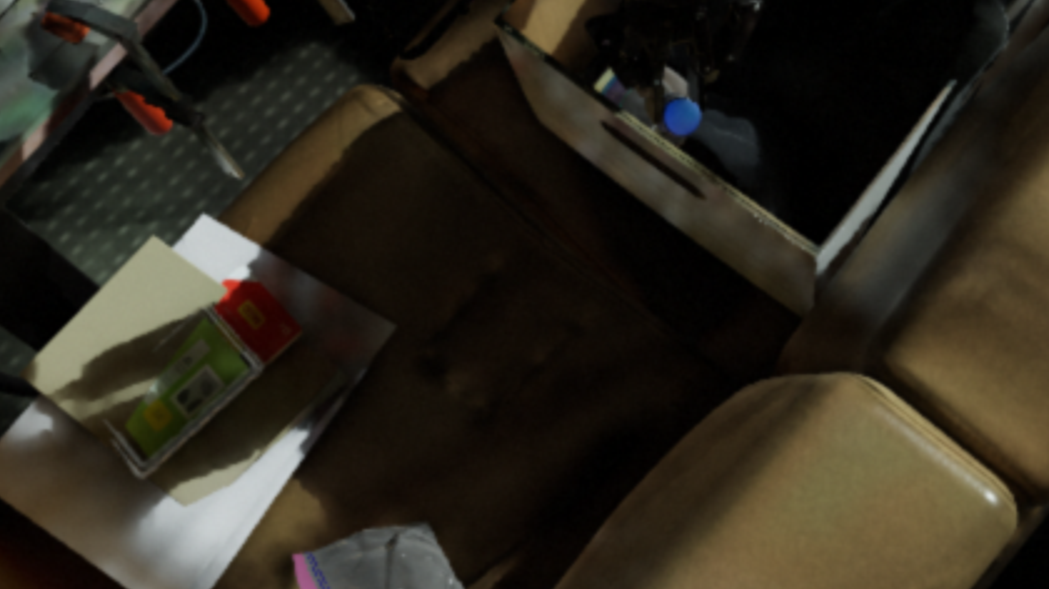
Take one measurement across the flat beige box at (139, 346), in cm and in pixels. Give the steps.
Actual size ≈ 16.3 cm
Edges: (78, 424), (201, 269)
Size in pixels = √((201 - 78)² + (424 - 269)²) = 198 px
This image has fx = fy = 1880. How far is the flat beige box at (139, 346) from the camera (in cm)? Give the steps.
Depth = focal length · actual size / size in pixels = 1880 · 16.3 / 198 = 154.8 cm
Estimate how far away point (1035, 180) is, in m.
1.21
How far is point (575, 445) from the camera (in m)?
1.59
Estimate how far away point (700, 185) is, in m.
1.43
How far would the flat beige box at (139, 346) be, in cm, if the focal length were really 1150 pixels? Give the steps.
Depth = focal length · actual size / size in pixels = 1150 · 16.3 / 198 = 94.7 cm
